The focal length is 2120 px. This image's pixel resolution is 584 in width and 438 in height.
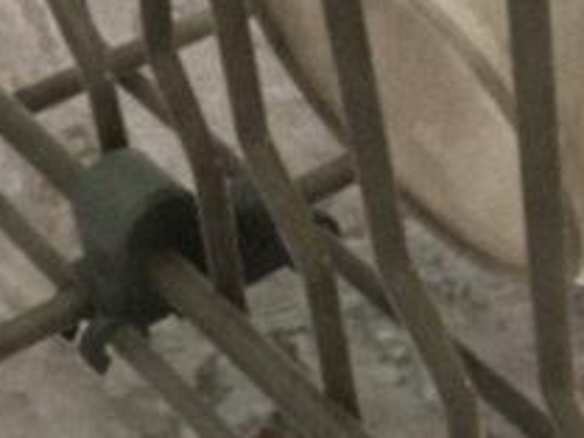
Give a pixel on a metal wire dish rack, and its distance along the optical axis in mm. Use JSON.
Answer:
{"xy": [185, 252], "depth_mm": 262}

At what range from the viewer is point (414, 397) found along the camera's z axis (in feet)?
0.980

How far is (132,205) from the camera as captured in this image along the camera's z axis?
255mm

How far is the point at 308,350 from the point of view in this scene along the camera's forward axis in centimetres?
31.0

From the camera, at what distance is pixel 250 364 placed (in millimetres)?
243

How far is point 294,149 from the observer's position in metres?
0.349

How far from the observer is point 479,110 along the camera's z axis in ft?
0.659

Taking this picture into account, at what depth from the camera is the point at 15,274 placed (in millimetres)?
334

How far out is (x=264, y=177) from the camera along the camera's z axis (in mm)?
226
